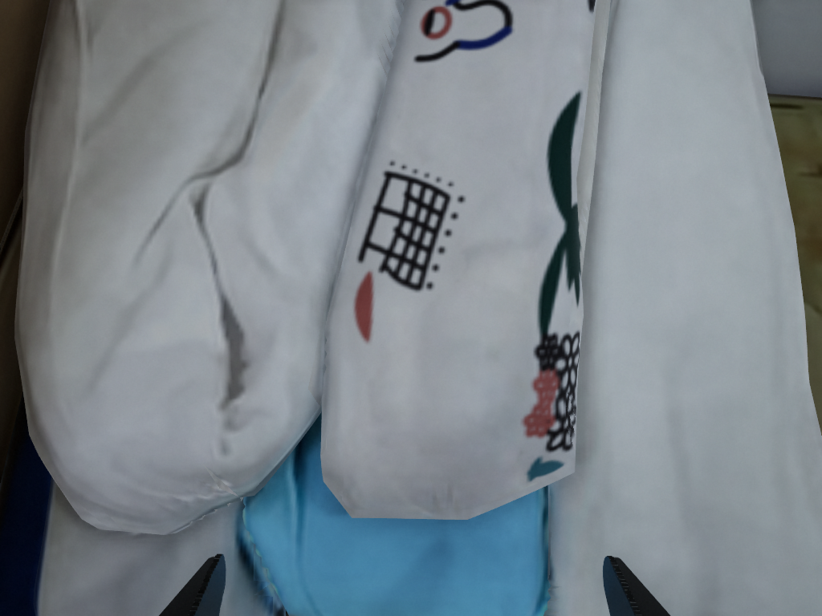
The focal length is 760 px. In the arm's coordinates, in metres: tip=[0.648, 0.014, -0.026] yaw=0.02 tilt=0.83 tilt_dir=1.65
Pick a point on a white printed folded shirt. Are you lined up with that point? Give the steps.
White printed folded shirt: pixel (476, 106)
Spot straight below the gripper: (430, 578)
Error right in the image ≈ 0.015 m
Error up in the image ≈ 0.114 m
Image right, in the arm's axes = (cos(yaw), sin(yaw)) = (cos(0.02), sin(0.02)) = (1.000, 0.020)
Image up, in the arm's axes = (-sin(yaw), cos(yaw)) = (-0.020, 1.000)
Move = error right × image right + error up × image up = 0.015 × (1.000, 0.020) + 0.114 × (-0.020, 1.000) = (0.013, 0.114) m
Goal = tip + move = (0.648, 0.014) + (0.013, 0.114) = (0.661, 0.128) m
Distance to move = √(0.013² + 0.114²) = 0.115 m
Lined up (within 0.02 m)? 0.115 ≥ 0.02, so no
